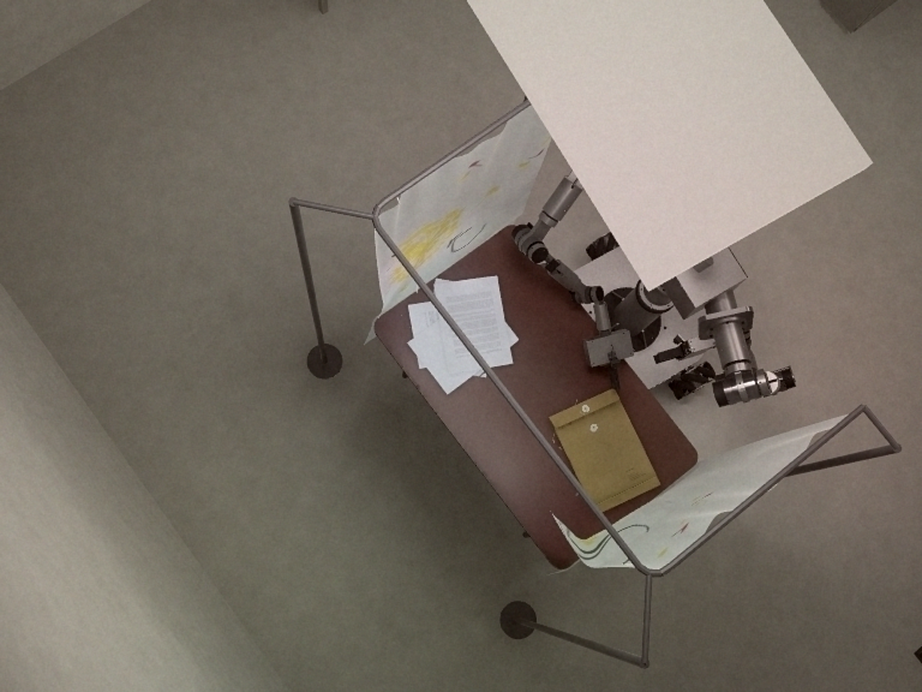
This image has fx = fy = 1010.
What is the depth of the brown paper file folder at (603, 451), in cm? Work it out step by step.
Real size ≈ 34.2 cm
Edges: (579, 402), (627, 500)
Size in pixels = √((627 - 579)² + (500 - 402)²) = 109 px
Depth = focal length × real size / size in pixels = 1010 × 34.2 / 109 = 316.9 cm
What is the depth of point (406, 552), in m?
3.809
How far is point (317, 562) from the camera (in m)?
3.770
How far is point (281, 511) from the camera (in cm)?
379.8
